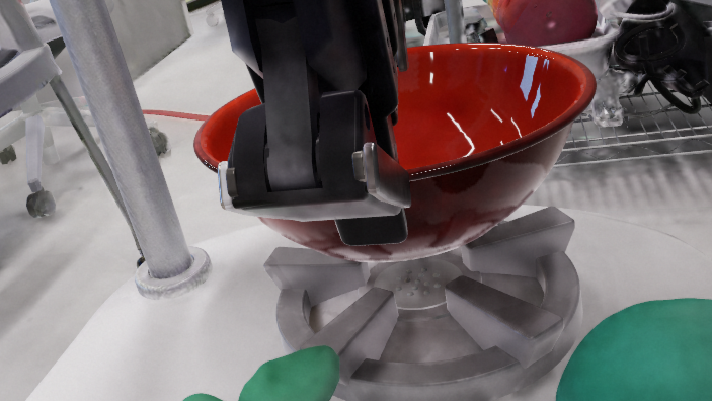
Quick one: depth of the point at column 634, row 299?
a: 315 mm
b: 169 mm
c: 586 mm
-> a: 315 mm
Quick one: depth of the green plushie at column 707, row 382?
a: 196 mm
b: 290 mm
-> a: 196 mm
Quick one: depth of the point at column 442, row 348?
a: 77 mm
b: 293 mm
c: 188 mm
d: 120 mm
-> b: 293 mm
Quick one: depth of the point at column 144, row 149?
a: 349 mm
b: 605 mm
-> a: 349 mm
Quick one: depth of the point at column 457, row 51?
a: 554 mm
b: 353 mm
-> b: 353 mm
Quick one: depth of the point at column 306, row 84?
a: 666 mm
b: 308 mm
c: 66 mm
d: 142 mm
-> d: 142 mm
